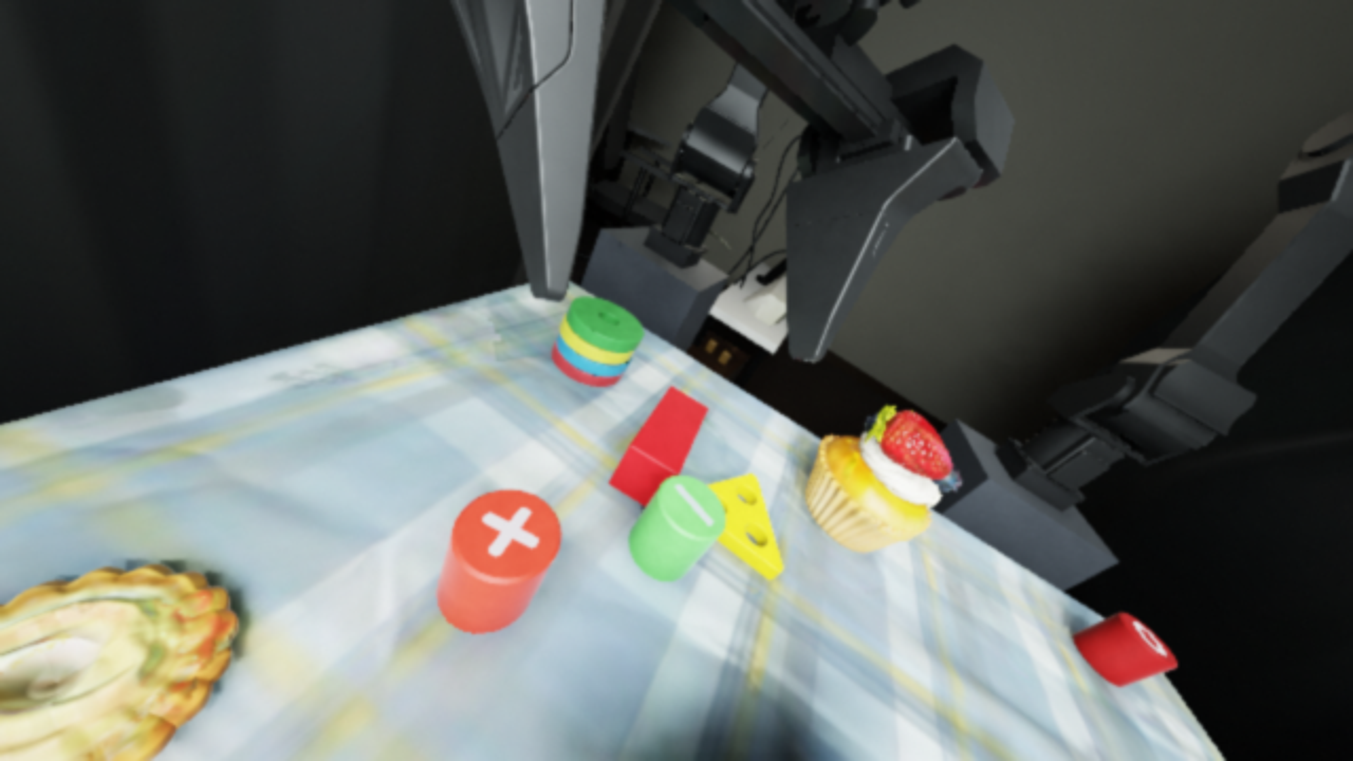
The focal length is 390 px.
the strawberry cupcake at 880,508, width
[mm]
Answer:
74 millimeters.
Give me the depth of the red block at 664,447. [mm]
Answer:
168 millimeters.
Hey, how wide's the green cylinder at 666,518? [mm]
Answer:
27 millimeters.
